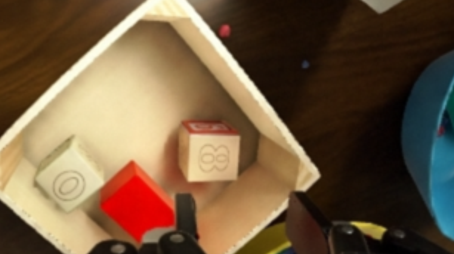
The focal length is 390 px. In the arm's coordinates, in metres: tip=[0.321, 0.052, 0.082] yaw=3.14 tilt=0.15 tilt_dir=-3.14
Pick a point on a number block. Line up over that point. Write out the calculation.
Number block: at (207, 154)
Spot straight below the gripper: (204, 165)
Offset right in the image ≈ 0.002 m
Offset up in the image ≈ 0.007 m
Image right, in the arm's axes = (cos(yaw), sin(yaw)) = (cos(3.14), sin(3.14)) = (-1.000, 0.002)
Image up, in the arm's axes = (-sin(yaw), cos(yaw)) = (-0.002, -1.000)
Move = offset right × image right + offset up × image up = 0.002 × (-1.000, 0.002) + 0.007 × (-0.002, -1.000) = (-0.002, -0.007) m
Target = tip + move = (0.321, 0.052) + (-0.002, -0.007) = (0.319, 0.045) m
Length of the move = √((-0.002)² + (-0.007)²) = 0.007 m
Lined up to begin with (within 0.02 m)? 0.007 < 0.02, so yes
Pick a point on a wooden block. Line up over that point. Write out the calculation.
Wooden block: at (67, 163)
Spot straight below the gripper: (204, 165)
Offset right in the image ≈ -0.077 m
Offset up in the image ≈ 0.006 m
Image right, in the arm's axes = (cos(yaw), sin(yaw)) = (cos(3.14), sin(3.14)) = (-1.000, 0.002)
Image up, in the arm's axes = (-sin(yaw), cos(yaw)) = (-0.002, -1.000)
Move = offset right × image right + offset up × image up = -0.077 × (-1.000, 0.002) + 0.006 × (-0.002, -1.000) = (0.077, -0.006) m
Target = tip + move = (0.321, 0.052) + (0.077, -0.006) = (0.398, 0.046) m
Length of the move = √(0.077² + (-0.006)²) = 0.077 m
Lined up to begin with (within 0.02 m)? 0.077 ≥ 0.02, so no
